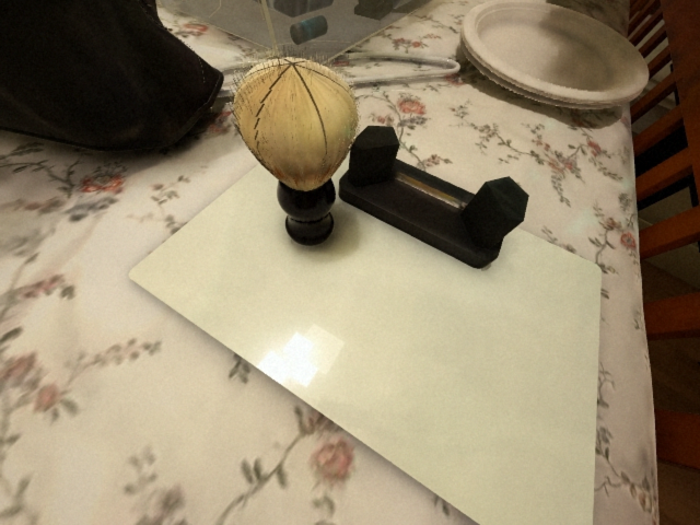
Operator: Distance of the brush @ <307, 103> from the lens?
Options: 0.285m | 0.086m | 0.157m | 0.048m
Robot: 0.086m
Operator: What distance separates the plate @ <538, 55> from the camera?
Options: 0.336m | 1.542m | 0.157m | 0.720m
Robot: 0.336m
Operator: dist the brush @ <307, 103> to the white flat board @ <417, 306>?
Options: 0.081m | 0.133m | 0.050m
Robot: 0.133m
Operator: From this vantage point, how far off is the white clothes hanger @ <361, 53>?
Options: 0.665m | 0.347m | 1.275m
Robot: 0.347m
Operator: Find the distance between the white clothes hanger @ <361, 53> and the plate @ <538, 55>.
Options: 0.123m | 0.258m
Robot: 0.258m
